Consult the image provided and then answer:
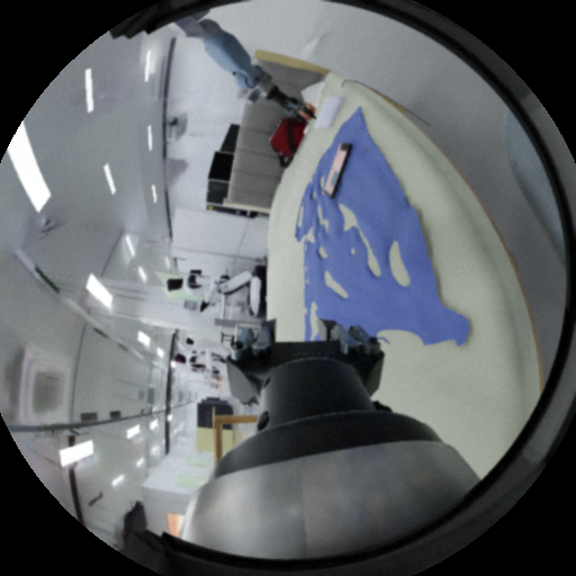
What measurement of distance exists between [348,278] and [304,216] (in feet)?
1.343

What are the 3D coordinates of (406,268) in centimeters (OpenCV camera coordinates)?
(17.5, -2.9, 28.6)

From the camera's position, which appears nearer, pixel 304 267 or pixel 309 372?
pixel 309 372

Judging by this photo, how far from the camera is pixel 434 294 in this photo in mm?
233

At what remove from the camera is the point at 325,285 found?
556 mm

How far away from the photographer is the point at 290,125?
904 mm

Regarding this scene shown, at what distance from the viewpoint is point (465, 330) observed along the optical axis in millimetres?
184

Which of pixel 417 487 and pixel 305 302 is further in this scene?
pixel 305 302

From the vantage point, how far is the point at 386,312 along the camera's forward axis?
321 mm

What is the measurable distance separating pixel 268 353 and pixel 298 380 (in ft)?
0.152

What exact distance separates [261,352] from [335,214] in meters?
0.493

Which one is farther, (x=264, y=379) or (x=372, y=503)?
(x=264, y=379)

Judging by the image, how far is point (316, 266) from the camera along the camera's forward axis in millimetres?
605

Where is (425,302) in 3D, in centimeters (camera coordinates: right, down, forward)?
(18.3, 1.9, 24.7)

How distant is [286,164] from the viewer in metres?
1.142

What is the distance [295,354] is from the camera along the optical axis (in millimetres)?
120

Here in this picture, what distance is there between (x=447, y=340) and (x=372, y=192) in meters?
0.304
